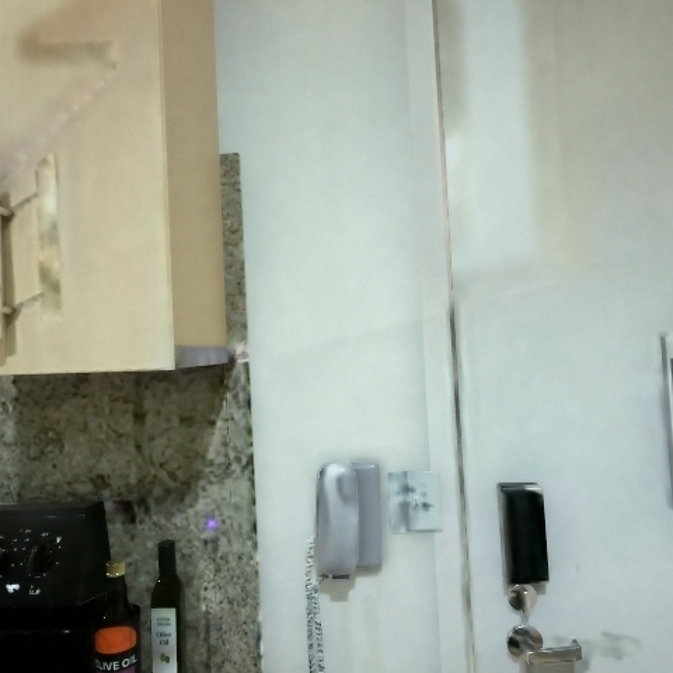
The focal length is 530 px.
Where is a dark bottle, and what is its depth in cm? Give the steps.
Position in the image: (166, 589)
Edge pixels: (150, 623), (186, 622)
Apparent size = √((186 − 150)² + (623 − 622)²) = 36 px
Real size ≈ 6.0 cm
Distance from the camera = focal length × real size / apparent size = 530 × 6.0 / 36 = 88.3 cm
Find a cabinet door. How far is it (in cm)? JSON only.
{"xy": [41, 129], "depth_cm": 68.6}
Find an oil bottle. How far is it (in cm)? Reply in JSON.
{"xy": [111, 644], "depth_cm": 86.1}
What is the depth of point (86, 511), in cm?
90.8
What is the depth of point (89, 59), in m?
0.685
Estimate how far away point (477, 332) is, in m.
0.971
